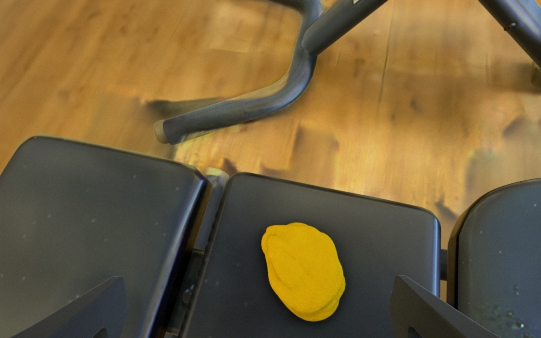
- the yellow cloth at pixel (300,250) ahead of fingertips along the gripper's pointing direction: 15.4 cm
- forward gap from the gripper tips along the gripper's pointing direction to the spot at pixel (139,222): 19.8 cm
- gap fingertips the spot at pixel (425,225): 26.1 cm
- approach-axis distance from the jaw tips to the spot at pixel (4,238): 19.2 cm
- the yellow cloth horizontal side vs hand: Right
- the spot at pixel (4,238) side-to-side offset relative to the gripper: 25.1 cm to the left
